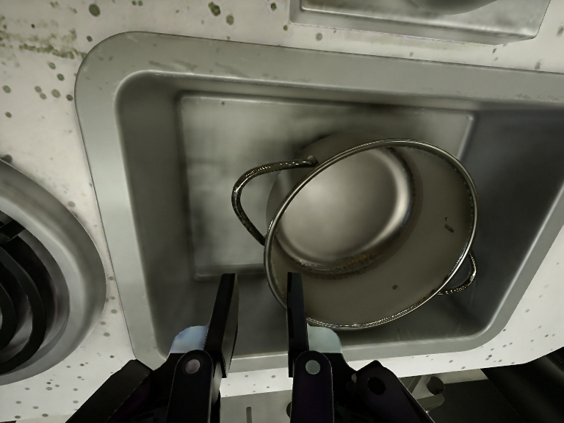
> Which sits in front relative to the camera, the silver pot at column 392, row 252 or pixel column 504, row 171? Reply in plain English.
Pretty sure it's pixel column 504, row 171.
> distance from camera to pixel column 16, row 195? Reply in plain English.
About 10.9 centimetres from the camera.
> I'd like to know which is nearer the camera: pixel column 525, row 412 or pixel column 200, row 25. Reply in plain English.
Going with pixel column 200, row 25.
> Is the gap between the camera and pixel column 101, row 42 smaller than 20 centimetres? Answer yes or no.
yes
> Please report the distance between the lens and pixel column 131, row 387. Reply in plain English.
Roughly 8.3 centimetres from the viewpoint.
> please estimate depth for pixel column 351, row 409
Reply in plain English.
I'd say 8.4 centimetres.
